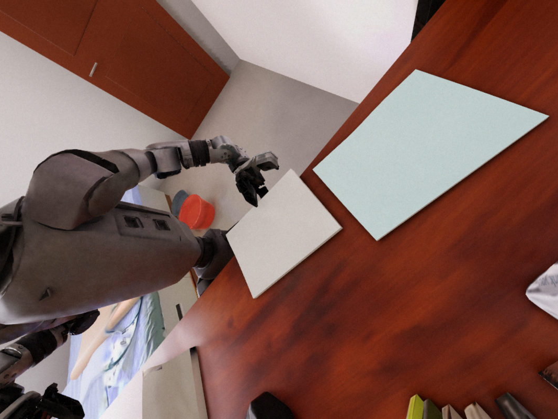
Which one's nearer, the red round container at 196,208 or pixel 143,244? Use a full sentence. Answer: In this photo, of the red round container at 196,208 and pixel 143,244, the one closer to the camera is pixel 143,244.
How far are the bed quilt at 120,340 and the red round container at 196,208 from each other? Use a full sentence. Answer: The 3D distance between the bed quilt at 120,340 and the red round container at 196,208 comes to 0.998 m.
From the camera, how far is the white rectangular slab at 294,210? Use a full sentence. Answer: The depth at the white rectangular slab at 294,210 is 0.393 m.
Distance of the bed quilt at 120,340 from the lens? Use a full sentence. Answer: From the viewpoint of this photo, the bed quilt at 120,340 is 1.168 m away.
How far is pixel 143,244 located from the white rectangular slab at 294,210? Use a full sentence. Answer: The white rectangular slab at 294,210 lies at a distance from pixel 143,244 of about 0.281 m.
